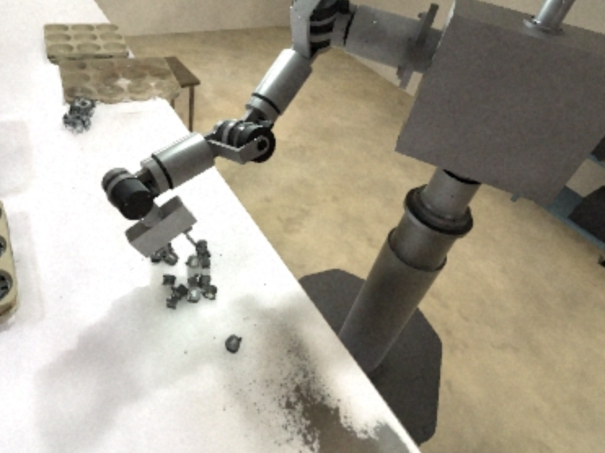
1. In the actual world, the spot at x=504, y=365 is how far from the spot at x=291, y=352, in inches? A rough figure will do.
59
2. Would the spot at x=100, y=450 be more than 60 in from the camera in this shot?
nope
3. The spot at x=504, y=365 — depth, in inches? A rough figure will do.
84
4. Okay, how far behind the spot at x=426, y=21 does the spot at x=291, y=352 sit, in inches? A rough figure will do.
12
